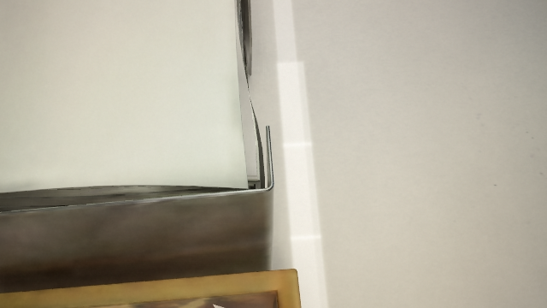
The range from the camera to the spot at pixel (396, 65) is 37.5 cm.
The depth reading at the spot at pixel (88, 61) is 24.8 cm.
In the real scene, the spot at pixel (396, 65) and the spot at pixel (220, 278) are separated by 16.9 cm, point to point.
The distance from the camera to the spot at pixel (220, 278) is 25.9 cm.
